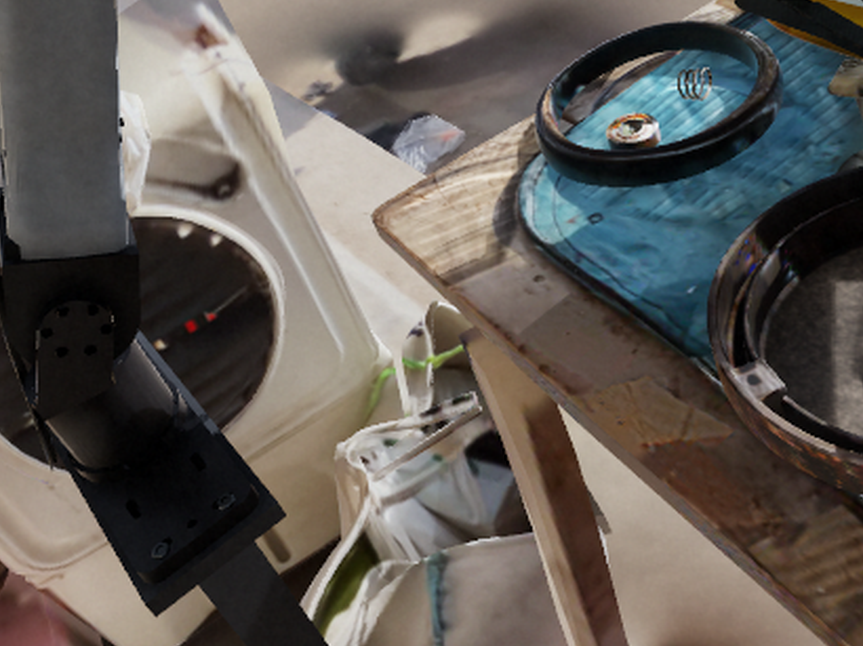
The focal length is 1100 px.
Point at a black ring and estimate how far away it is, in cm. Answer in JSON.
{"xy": [659, 160], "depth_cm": 65.7}
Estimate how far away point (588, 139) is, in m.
0.726
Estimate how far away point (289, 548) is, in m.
1.627
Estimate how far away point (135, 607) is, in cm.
154.1
